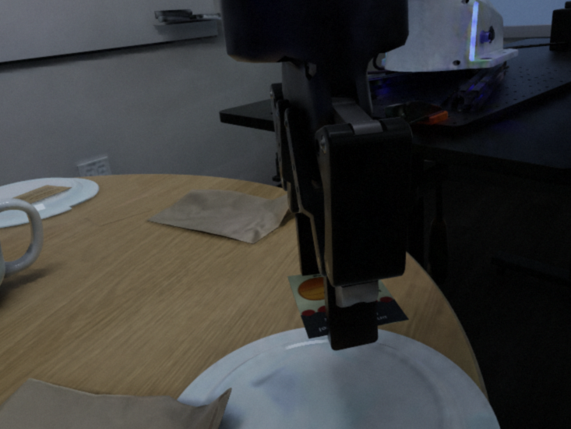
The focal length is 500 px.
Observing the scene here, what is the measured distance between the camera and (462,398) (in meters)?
0.279

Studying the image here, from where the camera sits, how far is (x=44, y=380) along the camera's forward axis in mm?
348

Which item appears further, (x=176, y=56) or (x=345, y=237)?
(x=176, y=56)

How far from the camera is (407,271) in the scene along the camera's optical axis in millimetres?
428

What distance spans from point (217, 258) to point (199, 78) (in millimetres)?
1750

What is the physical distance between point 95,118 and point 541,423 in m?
1.638

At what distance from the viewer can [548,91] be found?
0.699 metres

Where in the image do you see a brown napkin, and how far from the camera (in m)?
[244, 213], 0.590 m

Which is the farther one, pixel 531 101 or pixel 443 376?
pixel 531 101

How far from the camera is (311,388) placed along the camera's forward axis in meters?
0.293

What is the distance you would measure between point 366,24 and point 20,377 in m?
0.326

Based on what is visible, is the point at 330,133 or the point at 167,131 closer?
the point at 330,133

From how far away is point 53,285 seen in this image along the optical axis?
0.475 metres

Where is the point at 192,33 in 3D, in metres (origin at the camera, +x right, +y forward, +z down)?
(-0.361, 2.011, -0.712)

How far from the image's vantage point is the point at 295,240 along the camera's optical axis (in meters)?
0.510

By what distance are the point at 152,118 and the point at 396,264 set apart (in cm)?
190.9

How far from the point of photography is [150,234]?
563mm

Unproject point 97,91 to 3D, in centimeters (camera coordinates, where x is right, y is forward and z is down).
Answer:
(-64.0, 177.9, -42.0)
